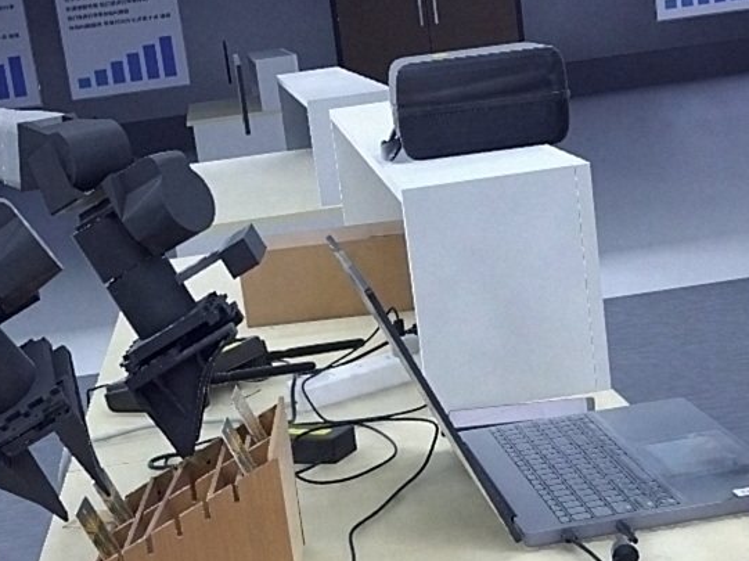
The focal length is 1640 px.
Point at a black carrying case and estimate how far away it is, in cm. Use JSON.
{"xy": [530, 81], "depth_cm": 197.9}
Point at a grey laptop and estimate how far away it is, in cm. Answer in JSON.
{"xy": [612, 455], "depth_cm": 152.0}
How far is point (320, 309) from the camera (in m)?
2.450
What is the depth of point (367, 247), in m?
2.416
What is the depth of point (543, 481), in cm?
147.0
